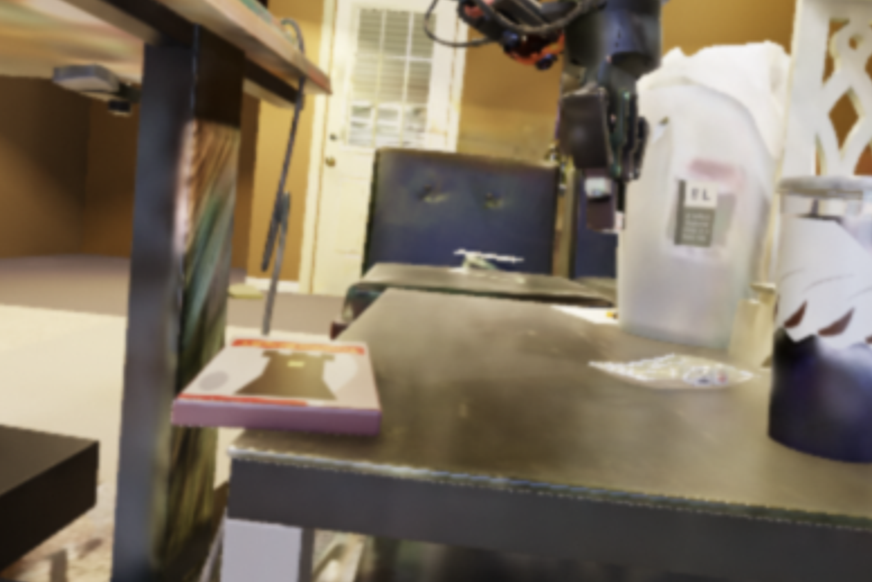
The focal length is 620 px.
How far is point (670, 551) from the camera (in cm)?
28.6
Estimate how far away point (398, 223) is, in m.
1.955
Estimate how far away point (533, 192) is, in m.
1.959
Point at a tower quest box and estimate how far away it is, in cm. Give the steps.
Pixel: (266, 394)
Endpoints: (193, 379), (377, 388)
Span in pixels = sqrt((377 - 193)^2 + (388 - 379)^2) = 184 px
Real span ≈ 10.4 cm
Depth = focal length * real span / span in pixels = 620 * 10.4 / 184 = 35.0 cm
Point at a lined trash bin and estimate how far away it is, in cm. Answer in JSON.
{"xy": [736, 68], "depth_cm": 66.4}
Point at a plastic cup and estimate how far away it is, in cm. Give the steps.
Pixel: (870, 288)
Endpoints: (858, 462), (869, 177)
Span in pixels = sqrt((869 - 858)^2 + (462 - 177)^2) = 285 px
Real span ≈ 15.9 cm
Depth = focal length * real span / span in pixels = 620 * 15.9 / 285 = 34.6 cm
